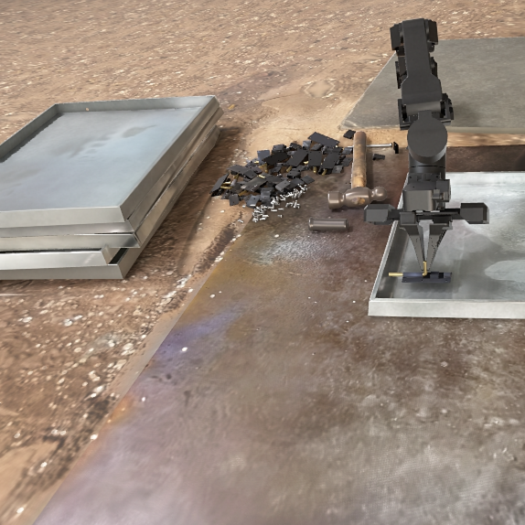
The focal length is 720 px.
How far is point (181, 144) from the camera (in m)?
1.480
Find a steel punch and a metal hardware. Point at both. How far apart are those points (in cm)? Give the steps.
Steel punch: pixel (328, 222), depth ~ 129.5 cm
Metal hardware: pixel (426, 277), depth ~ 110.8 cm
Gap across the image ~ 18.3 cm
Depth gap = 129.5 - 110.8 = 18.7 cm
Distance = sqrt(gap across the image**2 + depth gap**2) = sqrt(18.3**2 + 18.7**2) = 26.2 cm
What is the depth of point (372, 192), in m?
1.352
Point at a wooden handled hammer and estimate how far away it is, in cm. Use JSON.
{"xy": [337, 199], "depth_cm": 135.3}
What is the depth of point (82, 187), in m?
1.359
